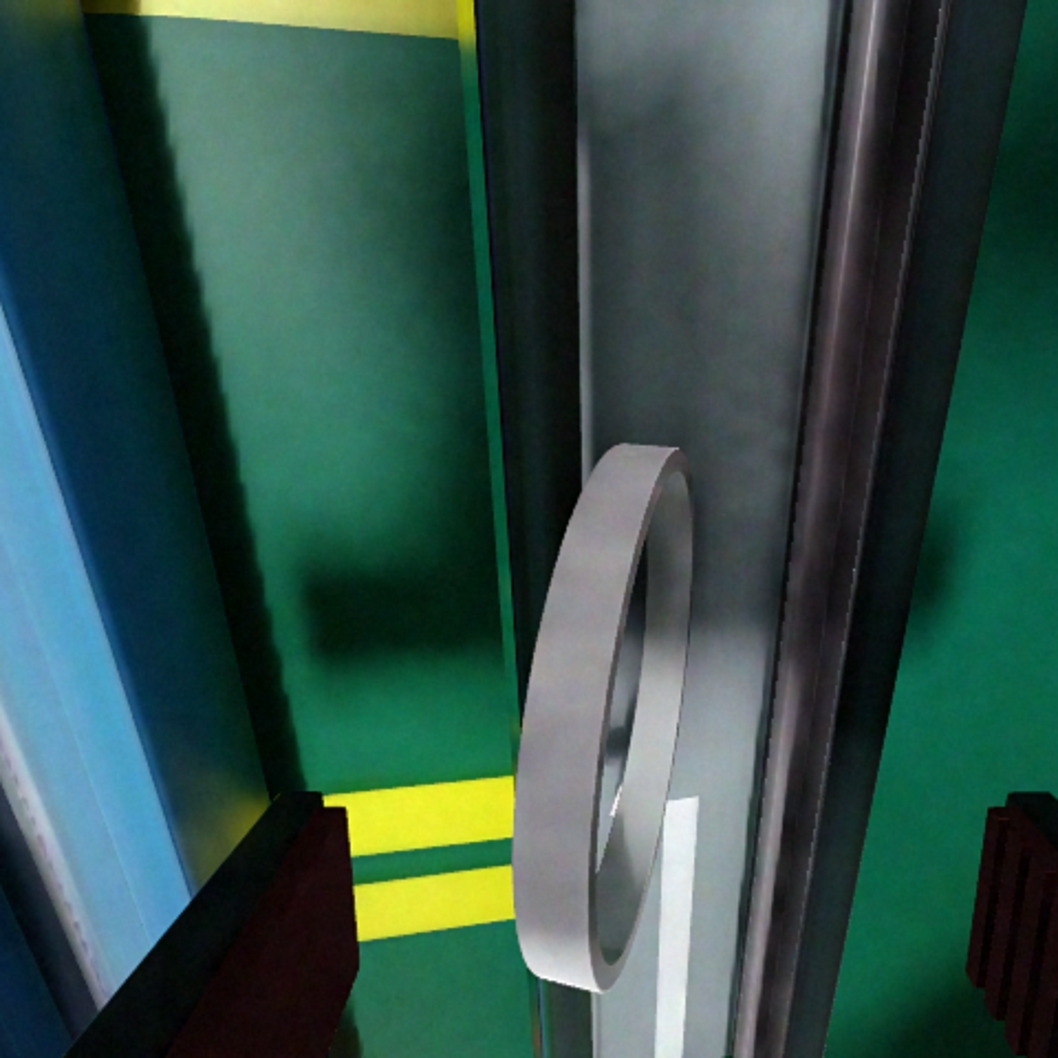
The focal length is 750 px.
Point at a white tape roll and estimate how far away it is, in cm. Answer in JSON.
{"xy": [585, 951], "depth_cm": 9.0}
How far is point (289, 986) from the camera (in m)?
0.07
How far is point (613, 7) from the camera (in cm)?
11.8
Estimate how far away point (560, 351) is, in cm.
9.6
